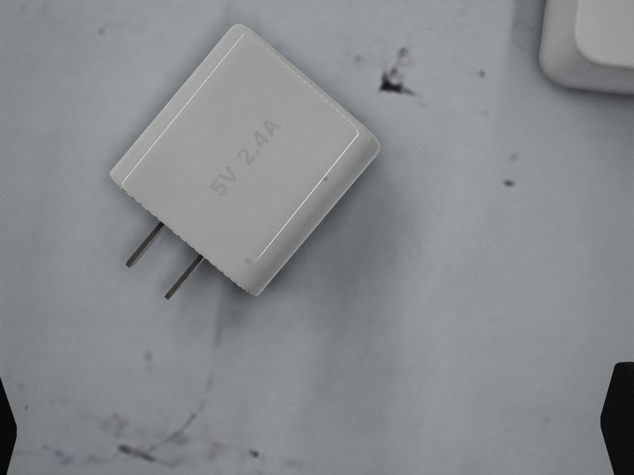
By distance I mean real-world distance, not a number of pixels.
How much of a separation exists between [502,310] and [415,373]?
0.030 m

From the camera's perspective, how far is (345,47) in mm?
188

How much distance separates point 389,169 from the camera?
18.9 centimetres

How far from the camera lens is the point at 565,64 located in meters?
0.173

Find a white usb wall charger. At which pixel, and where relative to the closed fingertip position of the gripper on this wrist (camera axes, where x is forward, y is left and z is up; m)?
(223, 184), offset (0.050, 0.021, 0.039)

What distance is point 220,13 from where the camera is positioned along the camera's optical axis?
188 millimetres

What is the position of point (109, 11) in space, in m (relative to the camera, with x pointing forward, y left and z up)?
(0.188, 0.058, 0.064)

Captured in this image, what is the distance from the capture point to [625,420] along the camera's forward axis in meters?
0.105

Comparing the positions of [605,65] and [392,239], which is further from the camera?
[392,239]

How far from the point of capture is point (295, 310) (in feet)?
0.623

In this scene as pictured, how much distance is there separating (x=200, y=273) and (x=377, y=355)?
55 millimetres

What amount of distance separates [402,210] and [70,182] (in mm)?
94

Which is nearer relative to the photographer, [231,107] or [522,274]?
[231,107]

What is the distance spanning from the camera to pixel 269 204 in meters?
0.161

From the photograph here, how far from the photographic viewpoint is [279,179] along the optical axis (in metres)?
0.161

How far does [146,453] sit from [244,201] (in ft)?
0.272

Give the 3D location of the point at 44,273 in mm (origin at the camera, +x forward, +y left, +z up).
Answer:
(190, 77, -10)
